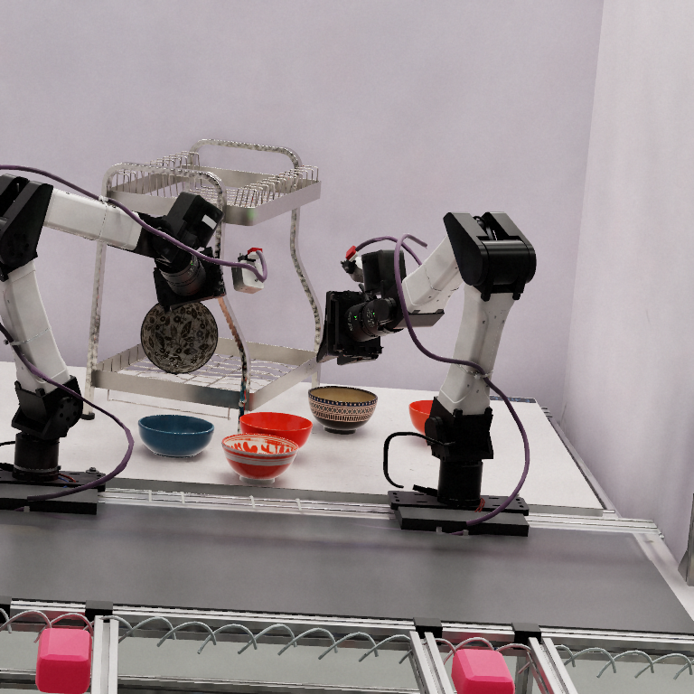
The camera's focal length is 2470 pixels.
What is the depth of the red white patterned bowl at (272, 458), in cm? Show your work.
Actual size ≈ 10.0 cm
Opposite edges: (225, 459), (293, 459)
Apparent size = 293 − 225 = 68 px
Depth = focal length × actual size / apparent size = 2470 × 10.0 / 68 = 363.2 cm
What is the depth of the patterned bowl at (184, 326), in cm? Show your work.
Actual size ≈ 11.7 cm
Opposite edges: (140, 339), (217, 337)
Apparent size = √((217 − 140)² + (339 − 337)²) = 77 px
Depth = focal length × actual size / apparent size = 2470 × 11.7 / 77 = 375.3 cm
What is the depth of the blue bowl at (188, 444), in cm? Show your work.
Actual size ≈ 11.3 cm
Opposite edges: (139, 436), (213, 436)
Apparent size = 213 − 139 = 74 px
Depth = focal length × actual size / apparent size = 2470 × 11.3 / 74 = 377.2 cm
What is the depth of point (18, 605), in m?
3.04
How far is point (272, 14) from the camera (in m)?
4.26
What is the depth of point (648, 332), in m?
3.77
